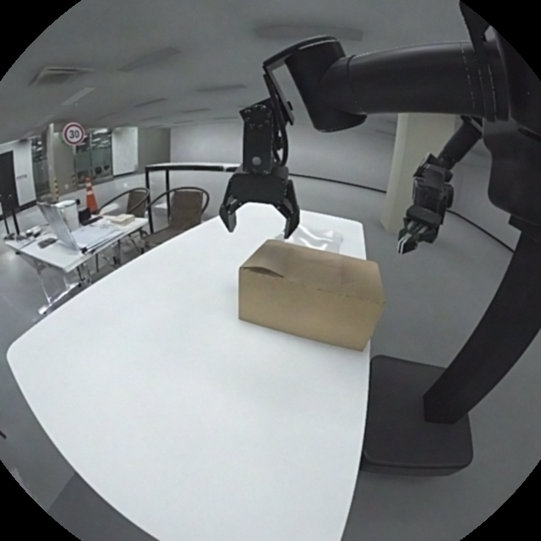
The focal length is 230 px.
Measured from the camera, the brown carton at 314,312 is 32.7 centimeters away.
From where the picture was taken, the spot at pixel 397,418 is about 68.2 centimeters away.
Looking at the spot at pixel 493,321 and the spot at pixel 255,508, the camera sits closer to the spot at pixel 255,508.
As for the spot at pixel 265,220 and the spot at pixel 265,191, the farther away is the spot at pixel 265,220.
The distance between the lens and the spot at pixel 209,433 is 20.7 centimeters.
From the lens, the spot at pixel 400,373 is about 88.5 centimeters away.
